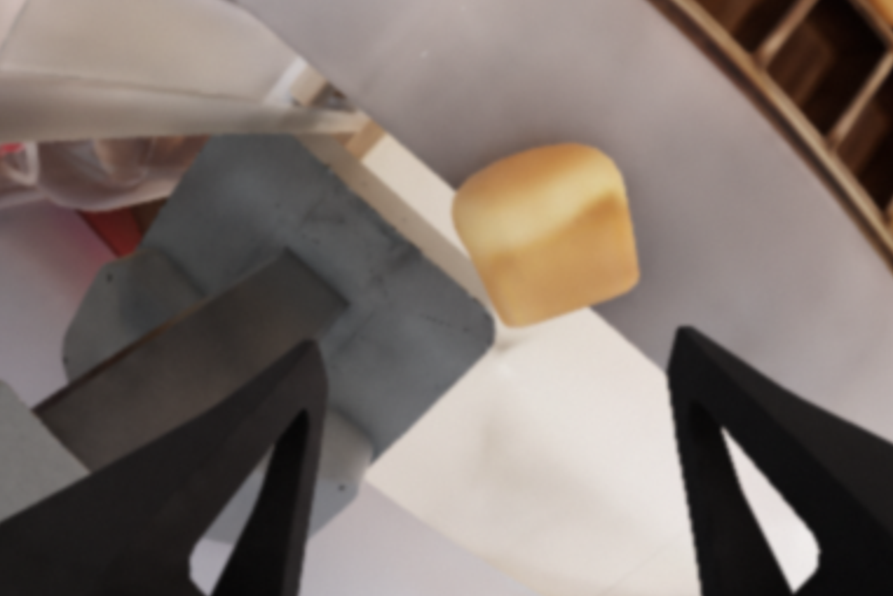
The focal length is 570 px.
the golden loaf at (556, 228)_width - 5.2 cm
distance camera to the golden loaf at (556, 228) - 16.9 cm
